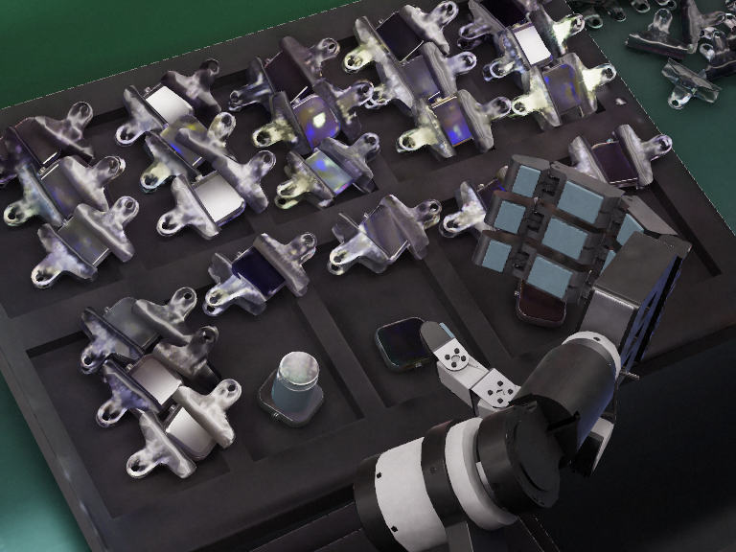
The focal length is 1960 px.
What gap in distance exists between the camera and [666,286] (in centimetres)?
137.6

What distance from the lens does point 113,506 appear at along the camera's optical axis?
1.399 m

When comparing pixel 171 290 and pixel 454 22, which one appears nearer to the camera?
pixel 171 290

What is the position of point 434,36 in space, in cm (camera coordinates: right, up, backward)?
(5.6, 20.2, -165.4)

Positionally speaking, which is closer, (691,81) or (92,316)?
(92,316)

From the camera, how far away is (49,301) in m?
1.482

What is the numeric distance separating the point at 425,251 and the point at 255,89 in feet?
0.650

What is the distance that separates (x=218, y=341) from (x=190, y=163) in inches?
6.10

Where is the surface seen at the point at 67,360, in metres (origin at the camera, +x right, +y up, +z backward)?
(-0.223, -0.063, -1.457)

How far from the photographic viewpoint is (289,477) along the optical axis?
142.3 cm

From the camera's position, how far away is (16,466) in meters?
1.420

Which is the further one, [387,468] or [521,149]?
[521,149]

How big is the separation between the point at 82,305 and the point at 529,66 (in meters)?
0.449

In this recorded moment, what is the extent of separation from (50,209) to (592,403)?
19.85 inches

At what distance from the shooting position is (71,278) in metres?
1.497

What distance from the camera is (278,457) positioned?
1430mm

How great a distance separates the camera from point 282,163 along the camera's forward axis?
1.594 meters

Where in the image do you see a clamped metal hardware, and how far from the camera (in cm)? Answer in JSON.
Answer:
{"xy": [128, 394], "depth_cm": 142.6}
